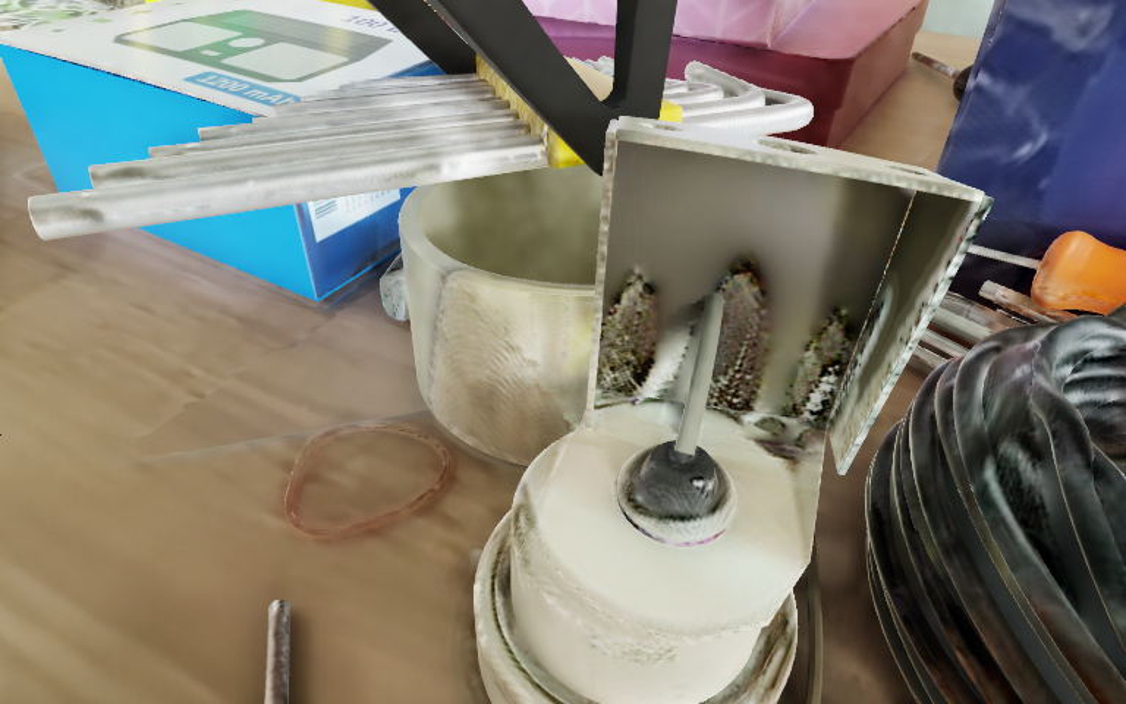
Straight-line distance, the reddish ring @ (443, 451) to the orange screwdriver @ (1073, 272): 6.7 inches.
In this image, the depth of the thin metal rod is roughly 5.0 inches.
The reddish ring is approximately 1.5 inches in width.
